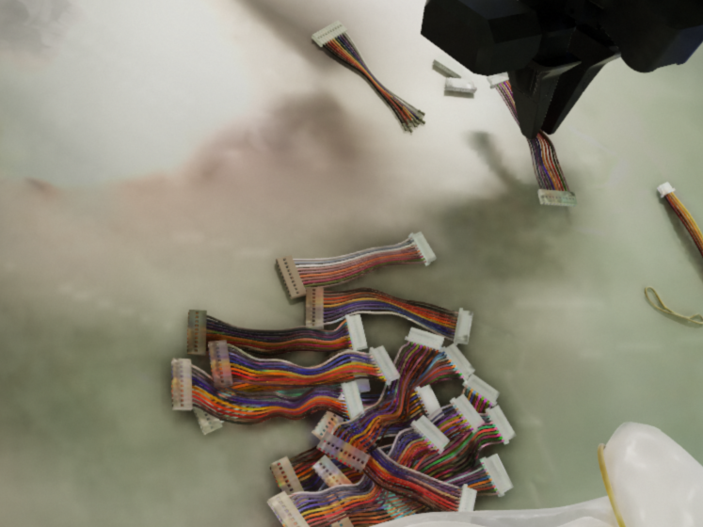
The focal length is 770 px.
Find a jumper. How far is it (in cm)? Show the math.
Location: (463, 327)
Edge pixels: (305, 304), (471, 322)
Size in the image = √((471 − 305)² + (322 − 304)²) = 167 px
True size ≈ 10.3 cm
Distance = focal length × true size / size in the image = 770 × 10.3 / 167 = 47.5 cm
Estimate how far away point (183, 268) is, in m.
0.436
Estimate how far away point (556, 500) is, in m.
0.453
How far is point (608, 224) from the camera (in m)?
0.550
